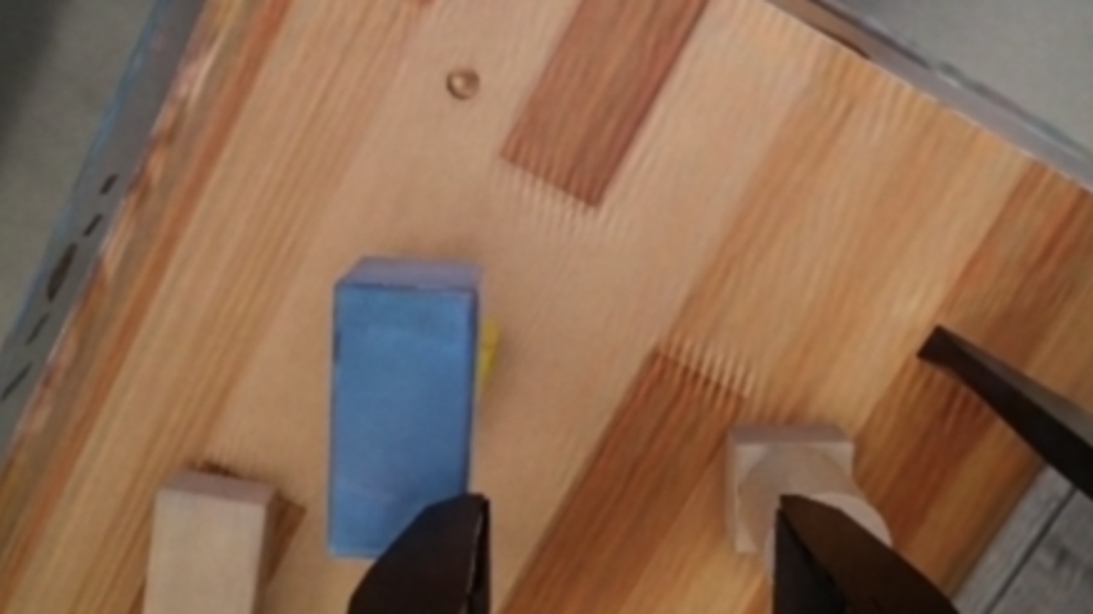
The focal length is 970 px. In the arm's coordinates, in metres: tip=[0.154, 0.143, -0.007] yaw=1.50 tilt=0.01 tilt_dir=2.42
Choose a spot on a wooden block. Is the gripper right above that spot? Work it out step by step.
Wooden block: at (825, 441)
Spot straight below the gripper: (599, 394)
Gap right in the image ≈ 0.058 m
Gap up in the image ≈ -0.008 m
Image right, in the arm's axes = (cos(yaw), sin(yaw)) = (cos(1.50), sin(1.50)) = (0.071, 0.997)
Image up, in the arm's axes = (-sin(yaw), cos(yaw)) = (-0.997, 0.071)
Move = gap right · image right + gap up · image up = 0.058 · (0.071, 0.997) + (-0.008) · (-0.997, 0.071) = (0.012, 0.057) m
New position = tip + move = (0.154, 0.143) + (0.012, 0.057) = (0.166, 0.200) m
Length of the move = √(0.012² + 0.057²) = 0.058 m
Lined up (within 0.02 m)? 0.058 ≥ 0.02, so no
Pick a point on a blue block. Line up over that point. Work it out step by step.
Blue block: at (383, 446)
Spot straight below the gripper: (599, 394)
Gap right in the image ≈ -0.048 m
Gap up in the image ≈ 0.009 m (measured in the arm's xy plane; from this camera angle, the point appears below the landing spot)
Image right, in the arm's axes = (cos(yaw), sin(yaw)) = (cos(1.50), sin(1.50)) = (0.071, 0.997)
Image up, in the arm's axes = (-sin(yaw), cos(yaw)) = (-0.997, 0.071)
Move = gap right · image right + gap up · image up = -0.048 · (0.071, 0.997) + 0.009 · (-0.997, 0.071) = (-0.012, -0.047) m
New position = tip + move = (0.154, 0.143) + (-0.012, -0.047) = (0.142, 0.096) m
Length of the move = √((-0.012)² + (-0.047)²) = 0.049 m
Lined up to begin with (within 0.02 m)? 0.049 ≥ 0.02, so no
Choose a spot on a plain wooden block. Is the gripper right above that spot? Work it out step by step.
Plain wooden block: at (222, 530)
Spot straight below the gripper: (599, 394)
Gap right in the image ≈ -0.098 m
Gap up in the image ≈ -0.031 m
Image right, in the arm's axes = (cos(yaw), sin(yaw)) = (cos(1.50), sin(1.50)) = (0.071, 0.997)
Image up, in the arm's axes = (-sin(yaw), cos(yaw)) = (-0.997, 0.071)
Move = gap right · image right + gap up · image up = -0.098 · (0.071, 0.997) + (-0.031) · (-0.997, 0.071) = (0.024, -0.100) m
New position = tip + move = (0.154, 0.143) + (0.024, -0.100) = (0.178, 0.043) m
Length of the move = √(0.024² + (-0.100)²) = 0.103 m
Lined up (within 0.02 m)? 0.103 ≥ 0.02, so no
